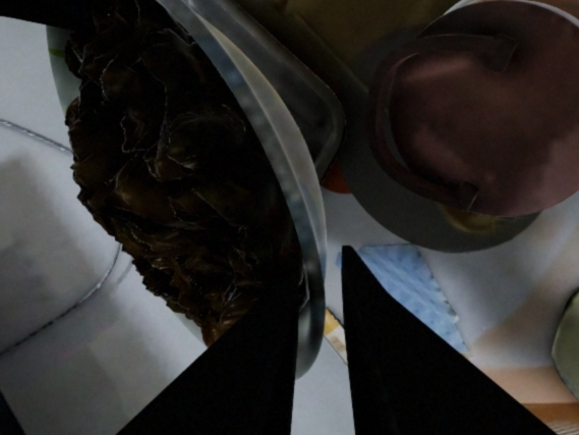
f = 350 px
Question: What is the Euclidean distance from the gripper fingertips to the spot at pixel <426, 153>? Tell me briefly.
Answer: 8.5 cm away.

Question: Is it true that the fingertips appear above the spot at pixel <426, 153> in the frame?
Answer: No.

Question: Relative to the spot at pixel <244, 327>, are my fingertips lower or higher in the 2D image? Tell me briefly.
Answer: The fingertips are higher in the 2D image.

